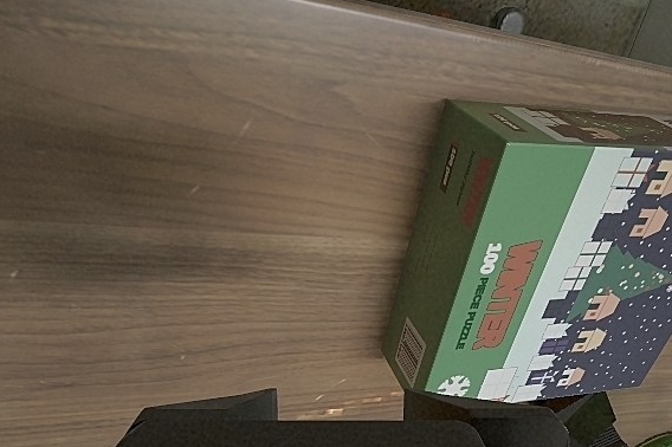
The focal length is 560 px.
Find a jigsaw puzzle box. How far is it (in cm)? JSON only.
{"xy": [594, 226], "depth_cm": 25.8}
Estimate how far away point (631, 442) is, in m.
0.503
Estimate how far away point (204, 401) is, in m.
0.133
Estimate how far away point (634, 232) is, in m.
0.267
